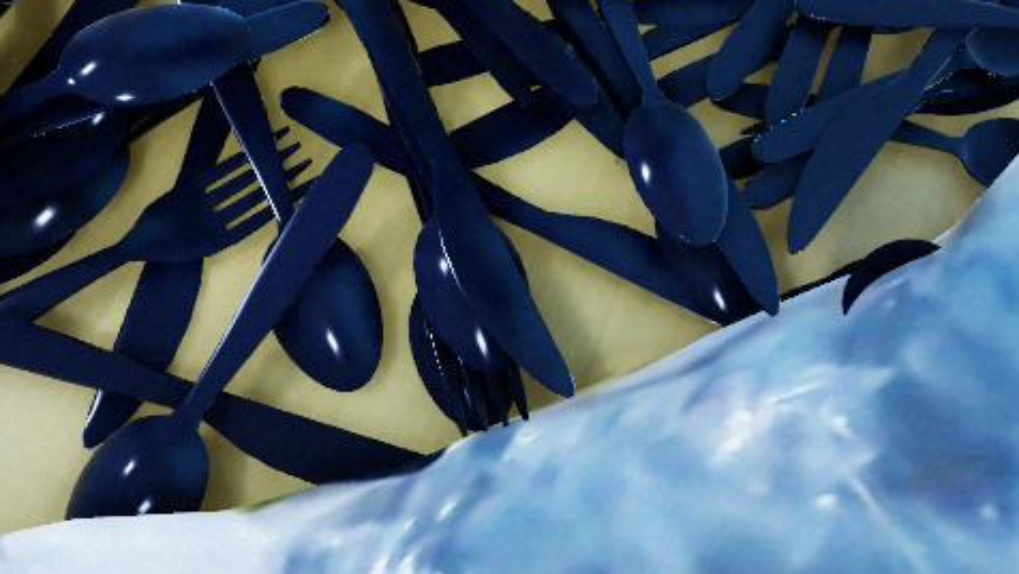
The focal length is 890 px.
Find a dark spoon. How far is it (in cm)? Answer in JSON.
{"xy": [337, 324], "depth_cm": 25.3}
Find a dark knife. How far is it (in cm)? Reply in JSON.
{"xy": [84, 369], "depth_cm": 23.8}
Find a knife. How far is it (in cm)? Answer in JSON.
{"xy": [863, 138], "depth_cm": 28.5}
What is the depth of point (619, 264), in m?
0.276
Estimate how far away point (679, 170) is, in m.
0.265
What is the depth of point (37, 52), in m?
0.259
